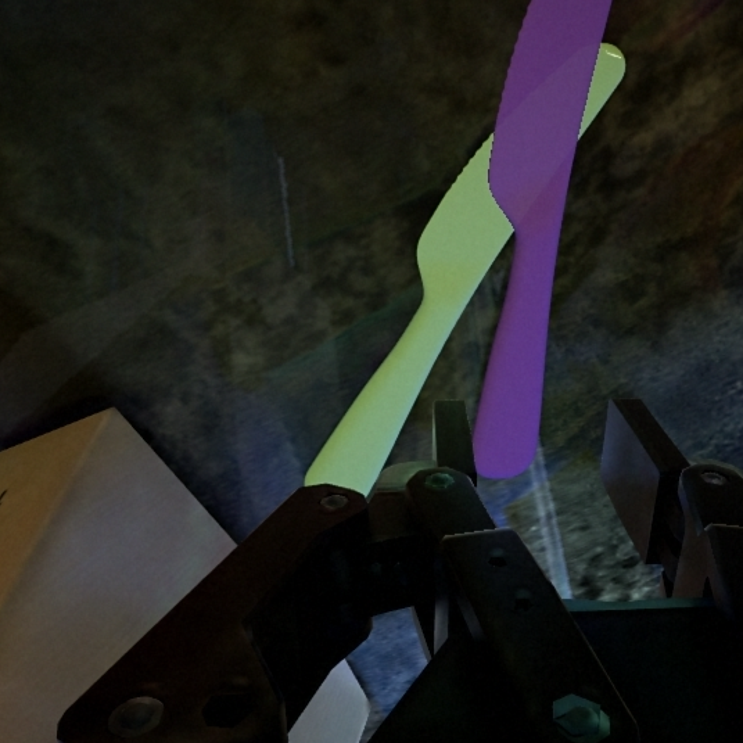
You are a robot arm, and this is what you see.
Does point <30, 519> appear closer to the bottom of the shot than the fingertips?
yes
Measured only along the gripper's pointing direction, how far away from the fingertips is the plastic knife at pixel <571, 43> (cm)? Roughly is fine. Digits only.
4
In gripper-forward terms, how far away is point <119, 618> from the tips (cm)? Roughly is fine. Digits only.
1
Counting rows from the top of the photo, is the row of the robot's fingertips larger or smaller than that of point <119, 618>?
smaller
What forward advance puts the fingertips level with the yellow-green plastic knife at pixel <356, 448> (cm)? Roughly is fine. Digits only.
6
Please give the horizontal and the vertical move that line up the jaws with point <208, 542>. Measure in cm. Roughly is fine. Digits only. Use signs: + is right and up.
-10, -7
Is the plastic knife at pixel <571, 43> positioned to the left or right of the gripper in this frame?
right
